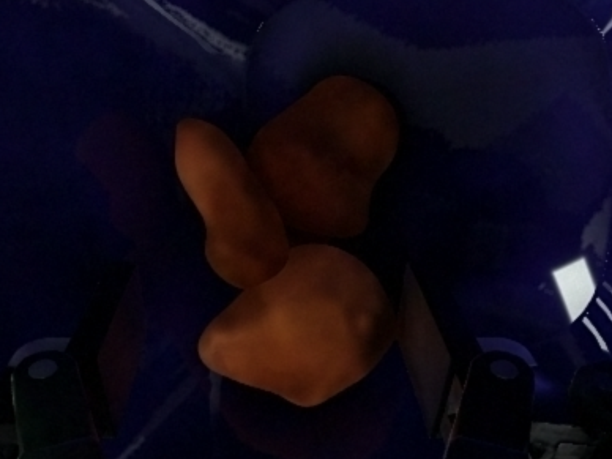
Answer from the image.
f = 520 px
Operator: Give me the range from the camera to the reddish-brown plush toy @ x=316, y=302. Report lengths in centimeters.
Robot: 11.4cm
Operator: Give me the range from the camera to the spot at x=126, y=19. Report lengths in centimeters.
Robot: 12.4cm
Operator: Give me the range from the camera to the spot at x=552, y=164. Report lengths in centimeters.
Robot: 12.7cm
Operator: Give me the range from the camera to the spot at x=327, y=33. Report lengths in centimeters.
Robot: 13.6cm
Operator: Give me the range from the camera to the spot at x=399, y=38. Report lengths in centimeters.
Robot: 13.1cm
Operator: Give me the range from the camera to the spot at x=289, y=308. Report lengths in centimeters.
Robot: 11.4cm
